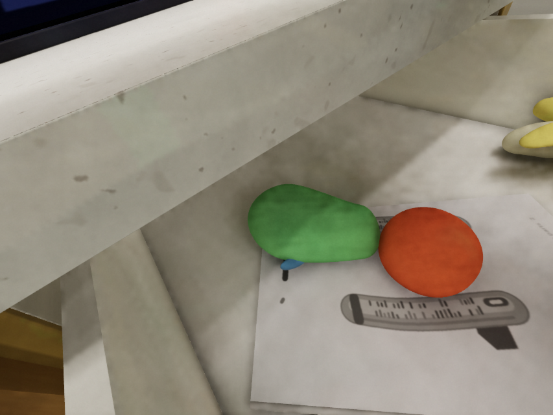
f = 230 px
Tell me the distance between the green toy fruit near (281, 229) and the red toy fruit near (412, 246). I need it in inches. Say it as you would aloud.
Three inches
Tell me the distance between the surface at (101, 6) and the surface at (421, 180). I need it in inches. Say it as you would aloud.
Twenty-two inches
Tell me the distance between the surface at (528, 239) and the surface at (467, 83). I need it in inches. Say it as you would aloud.
Seven inches
Tell me the distance between the surface at (509, 263) and the surface at (206, 358). I need it in inches. Say it as you would aloud.
Eight inches
How far does the green toy fruit near (281, 229) lie from the point of view of this shot (inches)? Say it as you would aloud.
Six inches
Which one's nearer, the surface at (528, 239) or the red toy fruit near (412, 246)?
The red toy fruit near (412, 246)
From the camera, how far is the surface at (509, 263) (inches)? Say it as you would aloud.
Six inches
